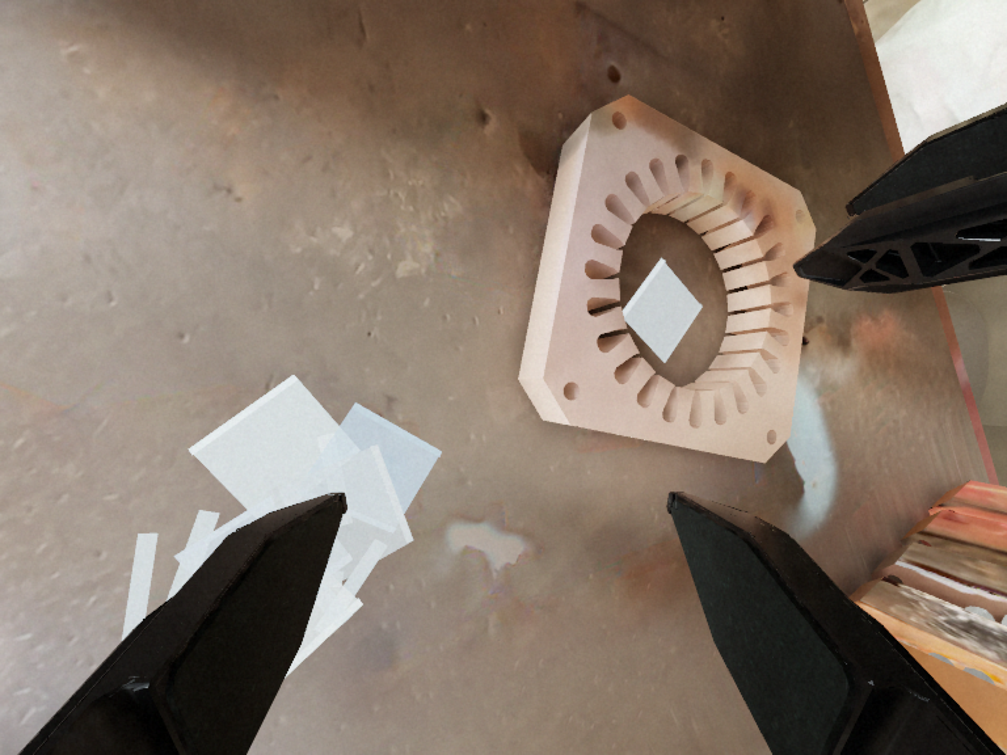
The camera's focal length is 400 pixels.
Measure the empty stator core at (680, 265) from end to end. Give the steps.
Physical span ≈ 12.8 cm
Endpoints: (647, 440), (705, 137)
Span in the image = √((705 - 647)² + (440 - 137)²) = 309 px
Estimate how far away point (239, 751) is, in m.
0.06
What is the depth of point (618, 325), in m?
0.15
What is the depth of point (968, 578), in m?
0.20
